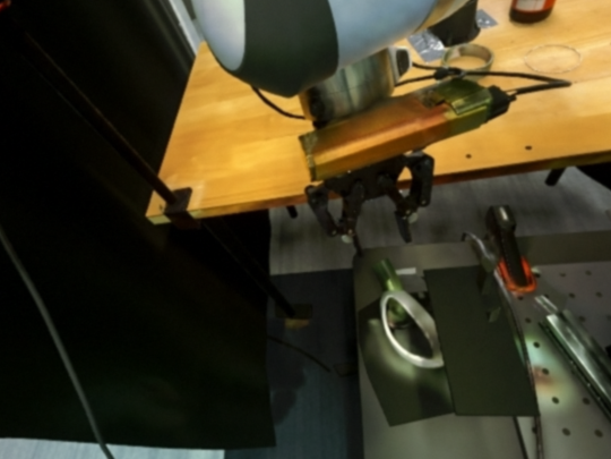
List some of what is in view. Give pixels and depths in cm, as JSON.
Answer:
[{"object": "tape roll", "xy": [473, 49], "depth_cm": 60.1}]

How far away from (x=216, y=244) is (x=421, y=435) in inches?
29.23

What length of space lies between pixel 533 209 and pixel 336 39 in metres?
1.485

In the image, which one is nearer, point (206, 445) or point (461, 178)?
point (461, 178)

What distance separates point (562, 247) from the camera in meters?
0.430

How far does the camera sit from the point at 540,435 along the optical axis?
13.16 inches

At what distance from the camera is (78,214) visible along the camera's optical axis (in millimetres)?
502

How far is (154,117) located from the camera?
0.722 meters

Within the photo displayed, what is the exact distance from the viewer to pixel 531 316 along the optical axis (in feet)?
1.279

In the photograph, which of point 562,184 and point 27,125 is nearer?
point 27,125

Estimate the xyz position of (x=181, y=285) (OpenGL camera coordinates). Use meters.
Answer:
(-0.289, -0.124, -0.768)

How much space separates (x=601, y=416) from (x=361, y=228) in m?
1.146

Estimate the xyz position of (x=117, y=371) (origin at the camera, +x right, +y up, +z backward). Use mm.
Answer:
(-295, -217, -521)

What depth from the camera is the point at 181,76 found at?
34.05 inches

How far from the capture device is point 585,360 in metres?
0.338

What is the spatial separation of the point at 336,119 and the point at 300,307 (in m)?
1.119

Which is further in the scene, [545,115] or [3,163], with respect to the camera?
[545,115]

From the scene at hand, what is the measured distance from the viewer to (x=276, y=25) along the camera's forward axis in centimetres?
13.2
